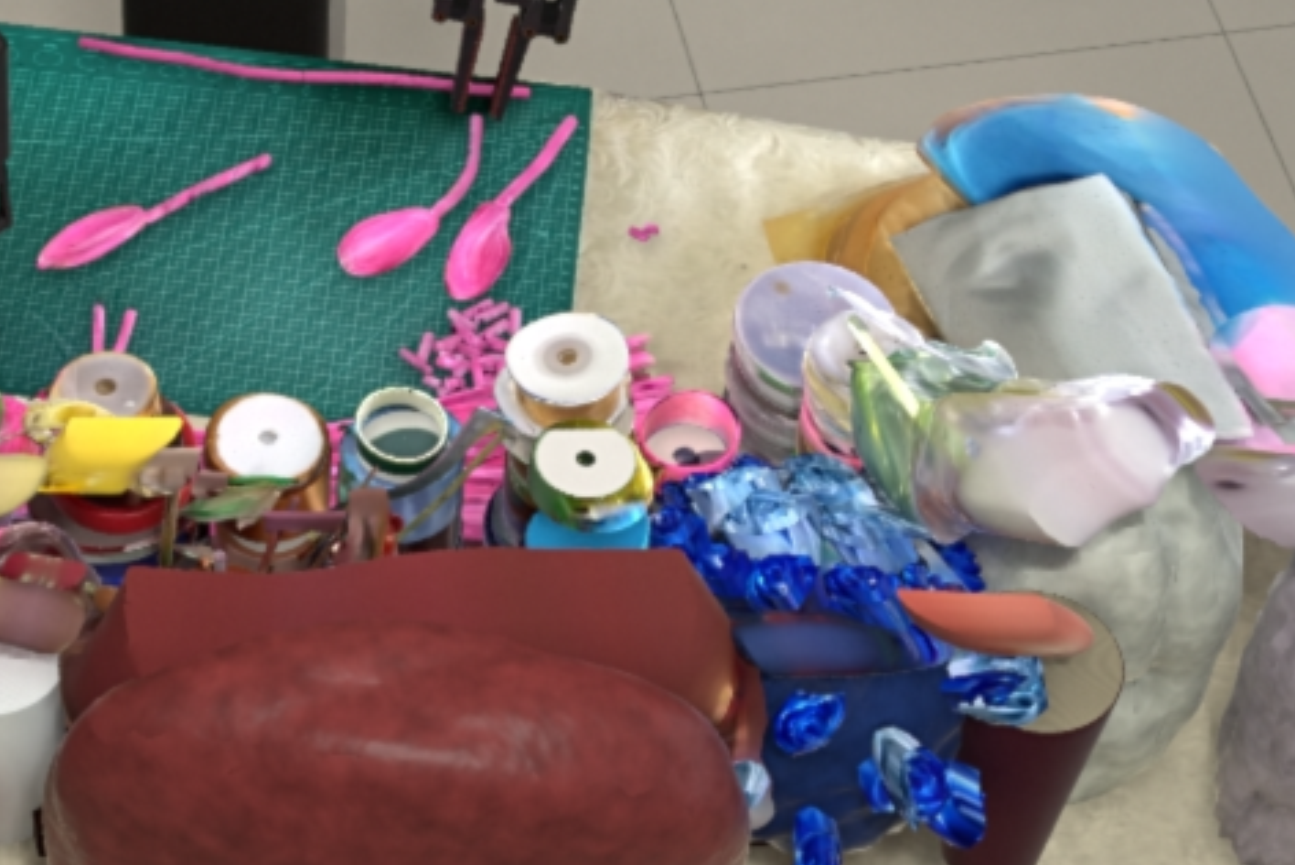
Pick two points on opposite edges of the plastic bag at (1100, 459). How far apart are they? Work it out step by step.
Actual size ≈ 14.4 cm
Edges: (966, 542), (1198, 400)
Size in the image = sqrt((1198 - 966)^2 + (542 - 400)^2) = 272 px
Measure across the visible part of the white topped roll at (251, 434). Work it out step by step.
Actual size ≈ 6.8 cm
Edges: (211, 418), (323, 463)
Size in the image = sqrt((323 - 211)^2 + (463 - 418)^2) = 121 px
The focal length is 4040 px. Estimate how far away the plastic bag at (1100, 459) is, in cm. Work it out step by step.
Distance from the camera = focal length * actual size / size in the image = 4040 * 14.4 / 272 = 213.9 cm
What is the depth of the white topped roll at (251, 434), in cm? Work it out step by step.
Distance from the camera = focal length * actual size / size in the image = 4040 * 6.8 / 121 = 227.0 cm
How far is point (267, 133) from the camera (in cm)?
257.1
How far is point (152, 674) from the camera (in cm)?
201.1
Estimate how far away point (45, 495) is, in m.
2.244
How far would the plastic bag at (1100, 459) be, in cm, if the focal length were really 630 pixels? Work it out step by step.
Distance from the camera = focal length * actual size / size in the image = 630 * 14.4 / 272 = 33.4 cm
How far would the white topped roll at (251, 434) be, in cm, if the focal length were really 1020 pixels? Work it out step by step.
Distance from the camera = focal length * actual size / size in the image = 1020 * 6.8 / 121 = 57.3 cm
